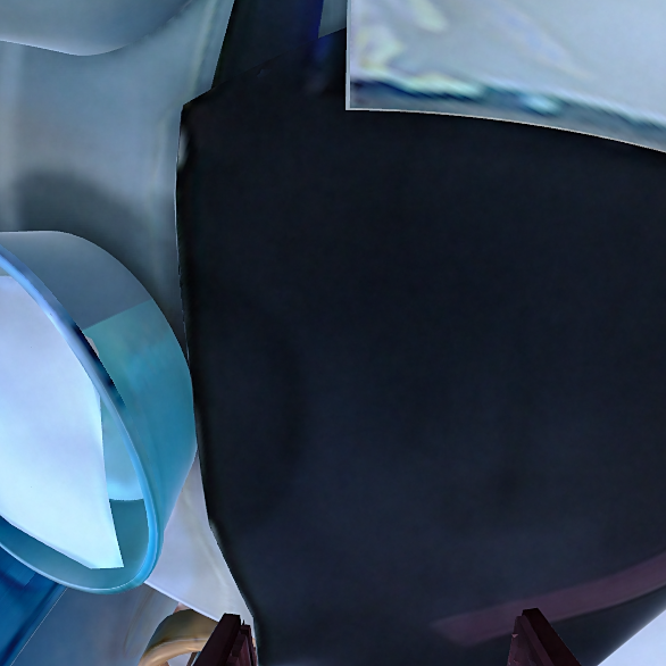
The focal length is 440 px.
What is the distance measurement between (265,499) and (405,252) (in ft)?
0.324

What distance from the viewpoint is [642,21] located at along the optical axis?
8.3 centimetres

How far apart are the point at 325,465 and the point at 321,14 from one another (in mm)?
142

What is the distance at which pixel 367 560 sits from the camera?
0.151 m

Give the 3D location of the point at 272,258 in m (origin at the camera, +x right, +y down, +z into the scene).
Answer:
(-0.017, -0.021, 0.125)

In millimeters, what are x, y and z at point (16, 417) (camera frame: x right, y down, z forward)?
(-109, 28, 124)

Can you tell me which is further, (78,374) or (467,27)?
(78,374)

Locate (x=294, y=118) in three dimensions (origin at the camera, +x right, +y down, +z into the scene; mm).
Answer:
(-11, -60, 114)

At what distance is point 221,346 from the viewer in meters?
0.138

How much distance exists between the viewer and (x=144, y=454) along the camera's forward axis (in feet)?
0.358

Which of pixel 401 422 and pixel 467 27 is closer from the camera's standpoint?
pixel 467 27

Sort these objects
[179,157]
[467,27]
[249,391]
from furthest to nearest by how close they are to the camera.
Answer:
1. [249,391]
2. [179,157]
3. [467,27]

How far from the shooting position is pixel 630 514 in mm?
112

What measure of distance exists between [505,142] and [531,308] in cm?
4.8

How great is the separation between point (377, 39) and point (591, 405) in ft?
0.389

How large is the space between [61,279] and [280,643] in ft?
0.580

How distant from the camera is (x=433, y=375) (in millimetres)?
128

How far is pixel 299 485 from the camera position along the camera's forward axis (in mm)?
148

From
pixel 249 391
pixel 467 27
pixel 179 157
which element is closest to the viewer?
pixel 467 27

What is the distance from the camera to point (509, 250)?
0.118m

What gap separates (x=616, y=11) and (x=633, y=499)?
149 millimetres

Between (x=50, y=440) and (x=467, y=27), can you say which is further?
(x=50, y=440)

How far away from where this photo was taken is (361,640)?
16.6 centimetres
